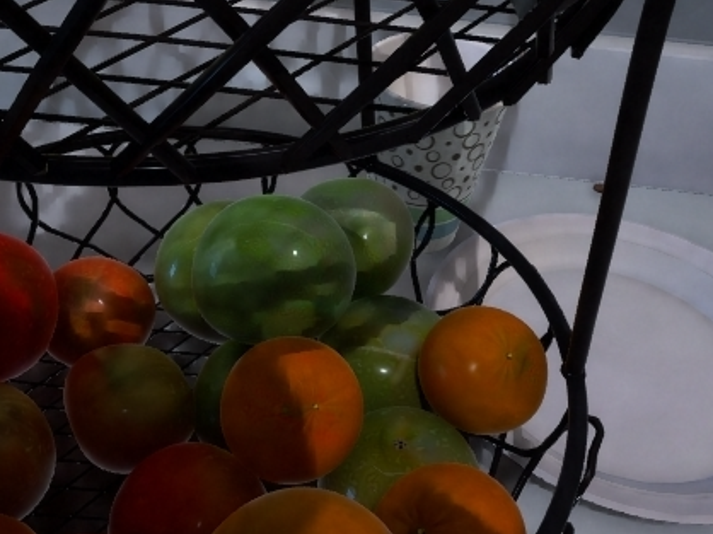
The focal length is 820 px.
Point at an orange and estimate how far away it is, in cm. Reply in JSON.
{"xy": [507, 383], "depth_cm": 31.9}
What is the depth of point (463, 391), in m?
0.318
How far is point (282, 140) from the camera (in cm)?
14.3
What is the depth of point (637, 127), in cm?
22.9
